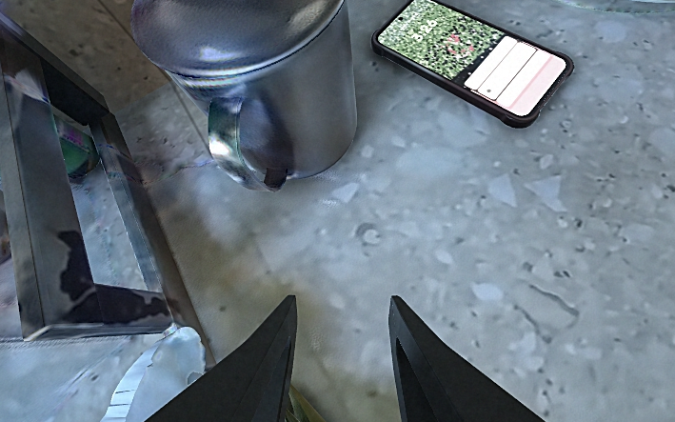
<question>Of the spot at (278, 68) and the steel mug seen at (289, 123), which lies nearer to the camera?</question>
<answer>Closer: the spot at (278, 68)</answer>
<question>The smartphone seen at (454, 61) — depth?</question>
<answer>Maybe 25.8 centimeters.</answer>
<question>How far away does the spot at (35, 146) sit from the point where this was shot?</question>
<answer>Roughly 16.4 centimeters from the viewpoint.</answer>
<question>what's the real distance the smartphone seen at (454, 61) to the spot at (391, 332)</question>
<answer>Straight line: 25.3 centimeters.</answer>
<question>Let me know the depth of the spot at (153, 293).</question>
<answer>Somewhere near 19.2 centimeters.</answer>
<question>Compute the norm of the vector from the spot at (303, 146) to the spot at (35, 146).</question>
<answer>About 15.2 centimeters.</answer>
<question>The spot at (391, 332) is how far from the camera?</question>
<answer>Close to 10.4 centimeters.</answer>
